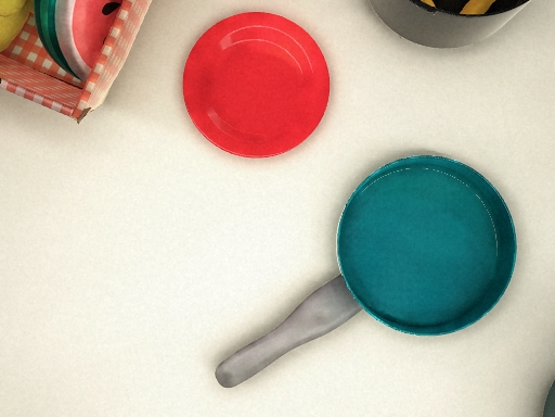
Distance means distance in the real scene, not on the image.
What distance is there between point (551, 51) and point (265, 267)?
0.791ft

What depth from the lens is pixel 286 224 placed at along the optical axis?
0.511 meters

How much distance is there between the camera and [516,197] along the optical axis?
515mm

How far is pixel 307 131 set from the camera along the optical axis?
0.507 m

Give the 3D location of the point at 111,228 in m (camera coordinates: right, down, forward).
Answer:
(-0.109, 0.013, 0.508)

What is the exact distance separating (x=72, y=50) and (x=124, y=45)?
34 millimetres

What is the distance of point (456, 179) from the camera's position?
513mm

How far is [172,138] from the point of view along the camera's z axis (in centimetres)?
51.2

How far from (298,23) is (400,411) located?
0.870 feet

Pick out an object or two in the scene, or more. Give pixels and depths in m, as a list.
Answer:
- teal frying pan [418,276]: 0.509 m
- red saucer [268,88]: 0.513 m

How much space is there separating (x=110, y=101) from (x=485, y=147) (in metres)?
0.252

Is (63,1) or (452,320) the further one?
(452,320)

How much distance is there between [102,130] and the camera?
1.676 ft

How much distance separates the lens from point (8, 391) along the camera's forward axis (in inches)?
19.76

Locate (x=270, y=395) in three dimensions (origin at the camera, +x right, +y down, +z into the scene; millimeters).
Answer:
(-5, 122, 506)

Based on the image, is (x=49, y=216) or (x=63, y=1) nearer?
(x=63, y=1)

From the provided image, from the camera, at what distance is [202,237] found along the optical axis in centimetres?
50.9
